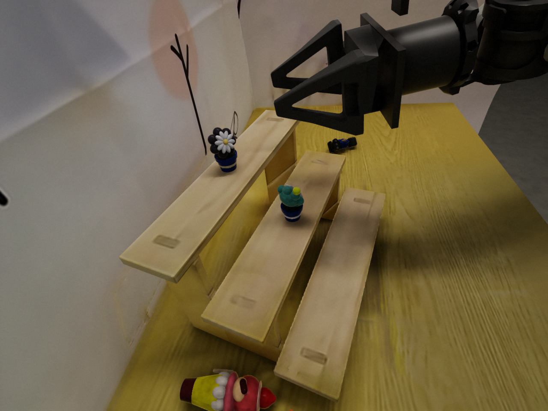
Input: How far does the camera sit from point column 179, row 224 in centimeters? A rough figure will do. Just the number.
Output: 26
Input: Find the distance between point column 179, row 224 and the toy character @ column 348, row 143. I need it in centimeters. A rough figure will do. Just the number.
Output: 46
Input: Please verify whether the lens is less than 38 centimeters from the toy character @ column 348, row 143. Answer yes or no.
Output: no
Input: Camera-to-point column 257, row 144 range in centimeters? A rough figure will do. Just the number.
Output: 35
Input: Which is closer: point column 164, row 226, point column 524, row 186?
Output: point column 164, row 226
Input: For this image, is point column 305, row 233 less than 50 centimeters away from the camera? Answer yes or no.
Output: yes
Input: How far is point column 221, row 296 to point column 313, row 53 in centimeters? A rough figure will do. Just the number.
Output: 25
